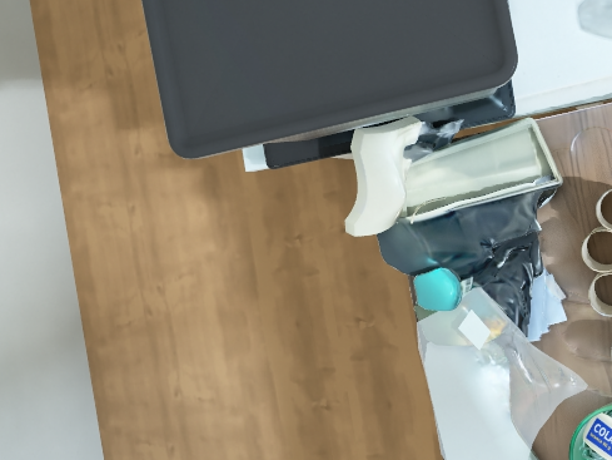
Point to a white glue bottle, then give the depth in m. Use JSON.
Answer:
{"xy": [607, 431], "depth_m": 1.307}

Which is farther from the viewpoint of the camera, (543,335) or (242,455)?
(242,455)

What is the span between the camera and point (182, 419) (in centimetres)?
247.2

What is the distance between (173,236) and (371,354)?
2.089 ft

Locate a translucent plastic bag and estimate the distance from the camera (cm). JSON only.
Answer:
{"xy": [493, 414], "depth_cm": 137.5}

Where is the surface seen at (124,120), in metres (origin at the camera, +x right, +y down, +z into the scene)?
(-0.507, -0.304, 2.489)

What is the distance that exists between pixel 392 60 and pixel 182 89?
290 millimetres

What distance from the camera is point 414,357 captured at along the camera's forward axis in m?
2.226

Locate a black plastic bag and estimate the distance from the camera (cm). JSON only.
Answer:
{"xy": [492, 243], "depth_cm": 133.9}

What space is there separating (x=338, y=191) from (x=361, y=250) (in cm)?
16.1

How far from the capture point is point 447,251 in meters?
1.371

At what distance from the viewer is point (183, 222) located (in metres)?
2.440

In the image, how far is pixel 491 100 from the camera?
54.36 inches

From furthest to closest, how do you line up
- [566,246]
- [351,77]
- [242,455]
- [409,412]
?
[242,455] → [409,412] → [566,246] → [351,77]

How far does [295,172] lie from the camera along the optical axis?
2.314 m

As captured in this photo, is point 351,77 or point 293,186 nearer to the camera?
point 351,77

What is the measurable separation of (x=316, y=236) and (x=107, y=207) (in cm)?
63.4

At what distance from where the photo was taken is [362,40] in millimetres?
1089

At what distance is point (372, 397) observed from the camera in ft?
7.453

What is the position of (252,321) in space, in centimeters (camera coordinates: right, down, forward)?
(-14.4, 24.4, 238.1)
